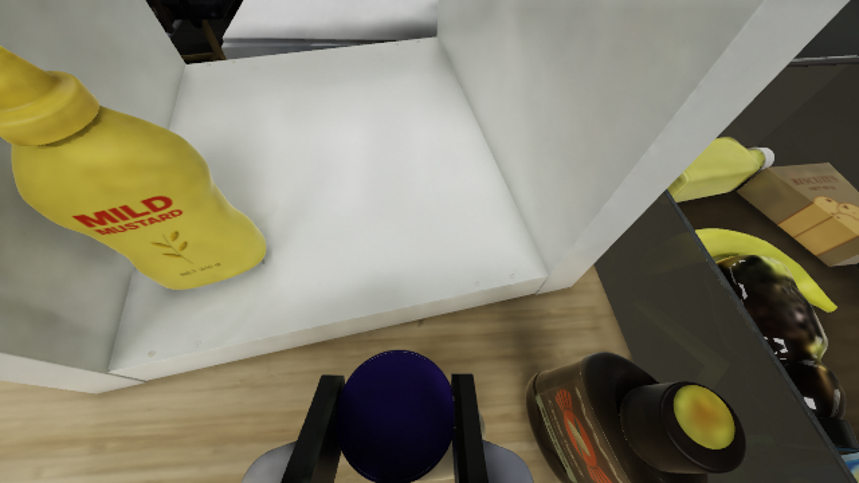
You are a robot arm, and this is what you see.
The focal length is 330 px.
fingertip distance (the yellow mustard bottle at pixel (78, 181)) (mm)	185
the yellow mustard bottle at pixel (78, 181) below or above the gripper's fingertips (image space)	above
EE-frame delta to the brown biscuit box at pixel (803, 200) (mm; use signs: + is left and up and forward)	[-379, 7, 223]
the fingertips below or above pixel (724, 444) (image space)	above
